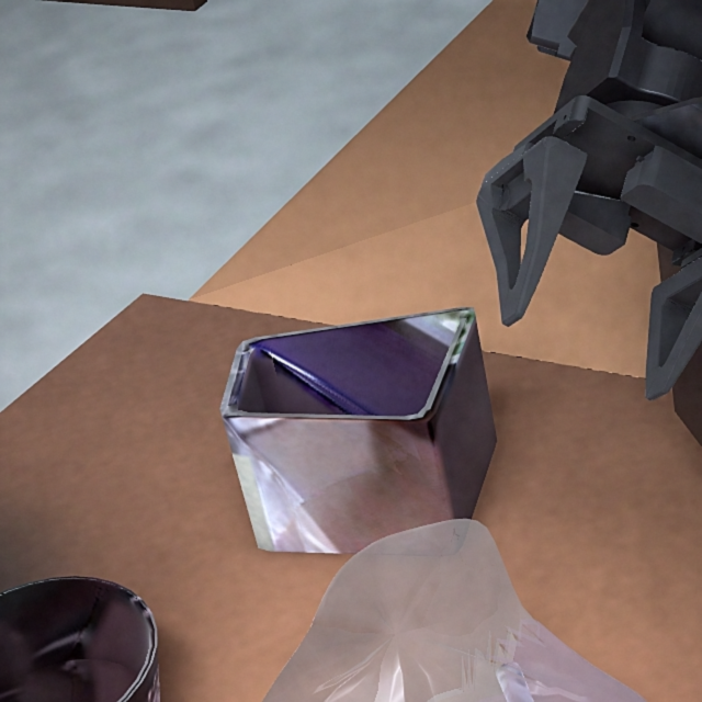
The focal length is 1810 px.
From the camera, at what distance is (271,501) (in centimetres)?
128.5

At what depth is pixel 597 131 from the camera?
811 millimetres

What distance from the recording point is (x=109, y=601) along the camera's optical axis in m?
1.217

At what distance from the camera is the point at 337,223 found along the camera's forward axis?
5.544ft

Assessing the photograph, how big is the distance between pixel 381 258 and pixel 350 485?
16.07 inches

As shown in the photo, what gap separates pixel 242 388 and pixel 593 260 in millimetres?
407

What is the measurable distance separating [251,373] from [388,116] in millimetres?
602

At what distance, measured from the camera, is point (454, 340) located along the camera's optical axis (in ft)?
4.211

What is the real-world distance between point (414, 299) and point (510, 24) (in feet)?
1.766

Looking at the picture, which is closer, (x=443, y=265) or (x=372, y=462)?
(x=372, y=462)

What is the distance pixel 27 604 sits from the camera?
1230mm

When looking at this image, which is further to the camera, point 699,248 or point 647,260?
point 647,260

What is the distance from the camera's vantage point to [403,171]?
1749 millimetres

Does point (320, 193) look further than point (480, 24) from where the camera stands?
No

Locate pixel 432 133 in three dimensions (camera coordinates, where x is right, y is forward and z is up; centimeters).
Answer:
(8.1, 180.3, 21.7)

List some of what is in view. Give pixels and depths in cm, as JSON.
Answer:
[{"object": "dark open box", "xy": [417, 453], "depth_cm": 122.4}]

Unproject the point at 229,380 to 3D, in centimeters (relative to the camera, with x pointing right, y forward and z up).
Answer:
(-8.6, 129.0, -2.1)

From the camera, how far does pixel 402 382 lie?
134.7 centimetres
